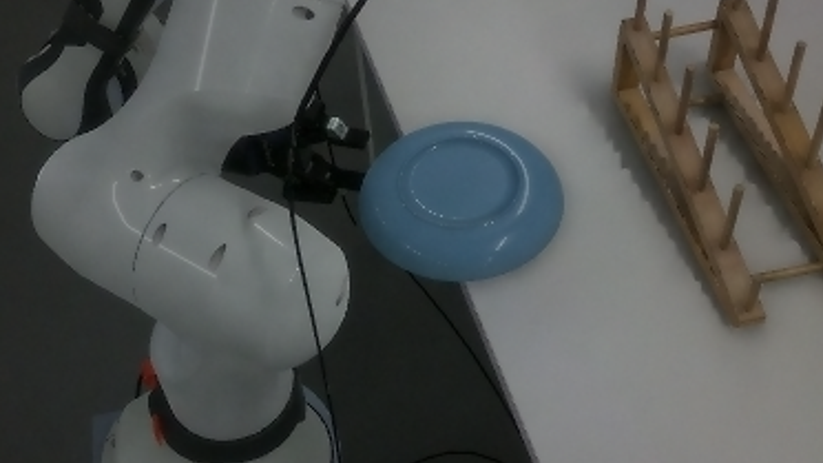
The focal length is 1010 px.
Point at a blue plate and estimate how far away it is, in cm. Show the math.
Position in the image: (476, 218)
Opposite edges: (358, 201), (564, 201)
Size in the image = 564 - 358 = 206 px
Actual size ≈ 19.5 cm
Depth = focal length * actual size / size in the image = 1010 * 19.5 / 206 = 95.6 cm
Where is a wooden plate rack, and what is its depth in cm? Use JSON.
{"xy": [684, 171], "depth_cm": 90.2}
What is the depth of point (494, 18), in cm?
115.1
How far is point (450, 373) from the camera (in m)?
1.732
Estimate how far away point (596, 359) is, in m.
0.856
